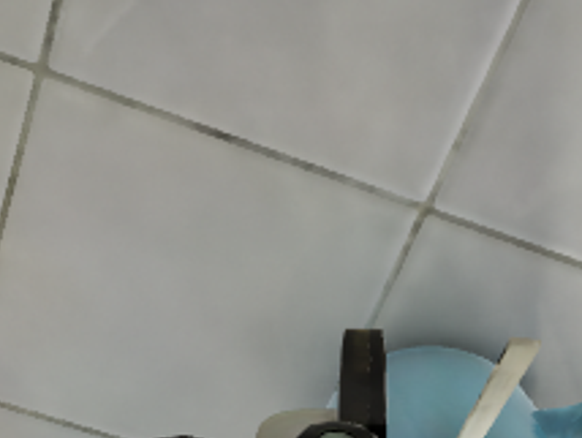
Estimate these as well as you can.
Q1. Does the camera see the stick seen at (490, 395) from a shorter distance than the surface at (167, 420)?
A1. Yep

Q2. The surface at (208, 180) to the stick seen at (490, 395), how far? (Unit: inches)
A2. 4.6 inches

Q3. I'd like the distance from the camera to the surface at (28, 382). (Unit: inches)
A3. 11.5 inches

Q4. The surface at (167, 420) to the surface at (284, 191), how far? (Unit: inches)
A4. 3.5 inches

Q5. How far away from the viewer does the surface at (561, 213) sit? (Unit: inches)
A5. 10.1 inches

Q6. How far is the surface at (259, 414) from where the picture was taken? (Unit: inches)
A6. 11.5 inches

